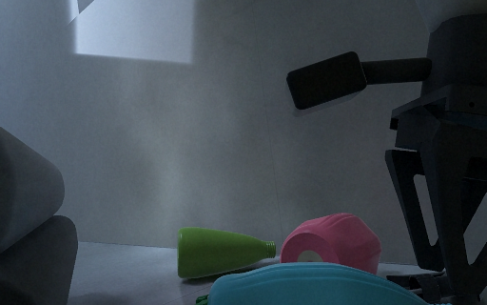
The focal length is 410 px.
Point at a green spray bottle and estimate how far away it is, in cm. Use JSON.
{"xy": [198, 247], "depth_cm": 56.6}
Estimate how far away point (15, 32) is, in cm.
153.5
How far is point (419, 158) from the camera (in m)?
0.27
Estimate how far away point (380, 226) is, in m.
0.53
